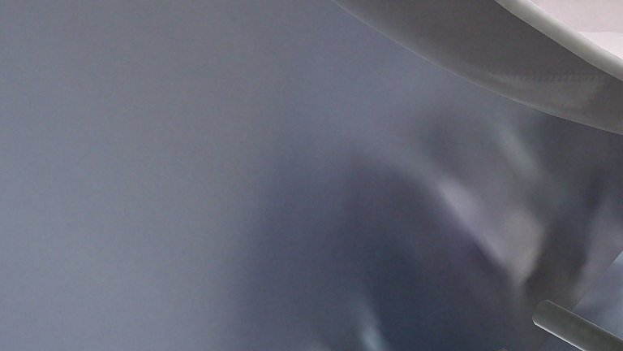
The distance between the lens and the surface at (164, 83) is 205 millimetres.
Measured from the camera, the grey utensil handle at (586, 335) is 202 millimetres away.
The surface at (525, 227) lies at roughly 238 millimetres from the camera.
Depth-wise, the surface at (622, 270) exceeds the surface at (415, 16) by 90 millimetres.
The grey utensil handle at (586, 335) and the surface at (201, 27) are 96 millimetres apart.
